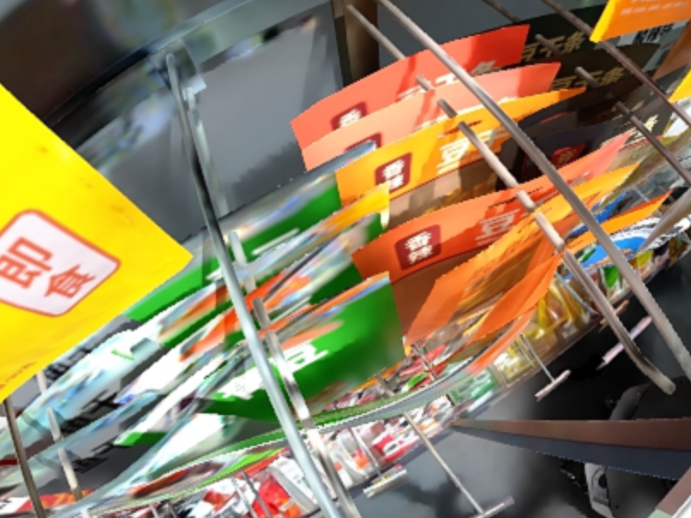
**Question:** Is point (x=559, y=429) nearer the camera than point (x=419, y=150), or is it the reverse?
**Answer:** Point (x=419, y=150)

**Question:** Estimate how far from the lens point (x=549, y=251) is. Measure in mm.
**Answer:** Roughly 330 millimeters

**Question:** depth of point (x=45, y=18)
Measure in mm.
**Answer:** Roughly 191 millimeters

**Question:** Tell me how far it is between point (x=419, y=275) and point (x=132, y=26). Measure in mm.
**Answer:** Roughly 251 millimeters

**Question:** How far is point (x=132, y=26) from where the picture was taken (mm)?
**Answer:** Roughly 235 millimeters

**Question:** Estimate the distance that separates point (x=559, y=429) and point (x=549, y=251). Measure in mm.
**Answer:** Roughly 219 millimeters

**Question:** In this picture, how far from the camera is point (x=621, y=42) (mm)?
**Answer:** Roughly 288 millimeters

